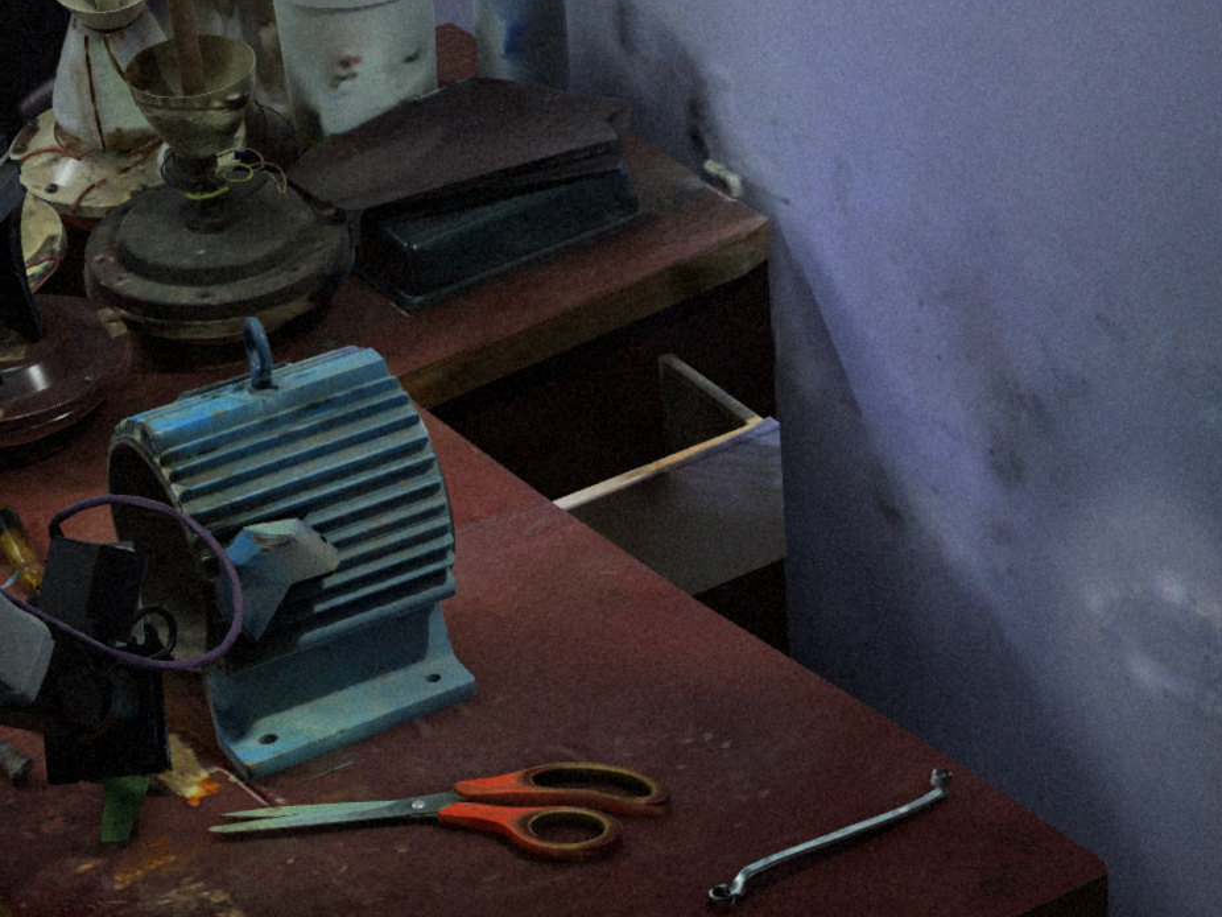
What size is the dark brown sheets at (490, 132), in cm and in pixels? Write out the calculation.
Actual size ~ 30.7 cm
Edge pixels: (286, 170), (631, 106)
Apparent size = sqrt((631 - 286)**2 + (170 - 106)**2) = 351 px
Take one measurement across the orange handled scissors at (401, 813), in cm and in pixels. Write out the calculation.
Actual size ~ 30.0 cm
Edge pixels: (228, 813), (666, 813)
Apparent size = 666 - 228 = 438 px
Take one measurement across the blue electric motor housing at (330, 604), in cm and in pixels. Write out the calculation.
Actual size ~ 26.9 cm
Edge pixels: (231, 378), (385, 729)
Apparent size = sqrt((385 - 231)**2 + (729 - 378)**2) = 383 px
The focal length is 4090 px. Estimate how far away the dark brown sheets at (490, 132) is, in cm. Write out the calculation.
Depth = focal length * actual size / apparent size = 4090 * 30.7 / 351 = 357.7 cm
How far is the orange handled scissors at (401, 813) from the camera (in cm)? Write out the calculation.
Depth = focal length * actual size / apparent size = 4090 * 30.0 / 438 = 280.1 cm
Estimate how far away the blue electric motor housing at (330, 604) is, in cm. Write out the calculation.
Depth = focal length * actual size / apparent size = 4090 * 26.9 / 383 = 287.3 cm
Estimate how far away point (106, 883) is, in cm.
274.8
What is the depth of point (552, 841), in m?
2.760
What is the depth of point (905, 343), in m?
3.385
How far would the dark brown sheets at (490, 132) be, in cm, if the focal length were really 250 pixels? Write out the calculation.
Depth = focal length * actual size / apparent size = 250 * 30.7 / 351 = 21.9 cm
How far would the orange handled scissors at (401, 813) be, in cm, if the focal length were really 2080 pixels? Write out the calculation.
Depth = focal length * actual size / apparent size = 2080 * 30.0 / 438 = 142.5 cm
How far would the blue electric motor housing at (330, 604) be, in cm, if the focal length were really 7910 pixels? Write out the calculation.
Depth = focal length * actual size / apparent size = 7910 * 26.9 / 383 = 555.6 cm
